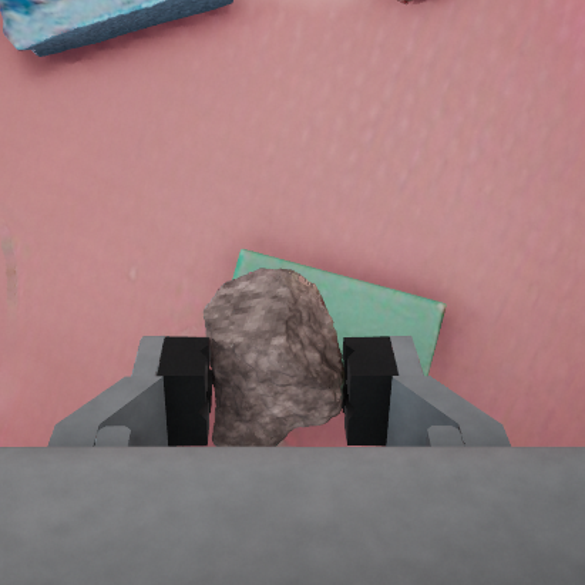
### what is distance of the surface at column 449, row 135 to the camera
approximately 25.2 cm

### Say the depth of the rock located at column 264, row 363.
approximately 16.9 cm

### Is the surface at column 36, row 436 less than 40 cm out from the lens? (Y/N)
Y

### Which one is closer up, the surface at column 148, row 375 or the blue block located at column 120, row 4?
the surface at column 148, row 375

